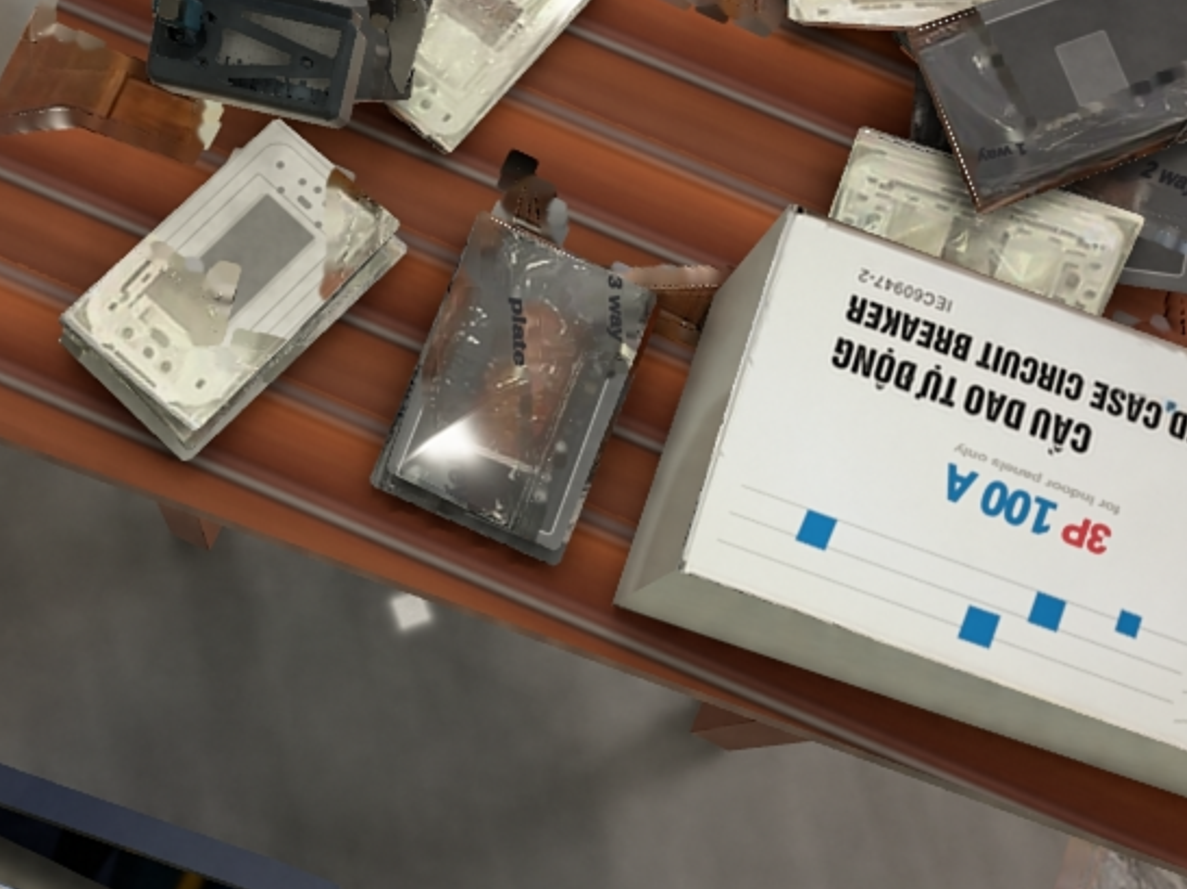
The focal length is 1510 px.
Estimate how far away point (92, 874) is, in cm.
112.8
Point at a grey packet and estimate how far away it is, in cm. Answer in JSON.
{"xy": [1066, 118], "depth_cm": 65.5}
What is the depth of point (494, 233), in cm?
66.0
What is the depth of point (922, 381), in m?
0.59
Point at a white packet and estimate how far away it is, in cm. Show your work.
Location: (218, 333)
Endpoints: (126, 377), (334, 166)
Size in the image = sqrt((334 - 126)^2 + (377 - 166)^2) = 296 px
Actual size: about 12.6 cm
Distance from the camera = focal length * actual size / size in the image = 1510 * 12.6 / 296 = 64.3 cm
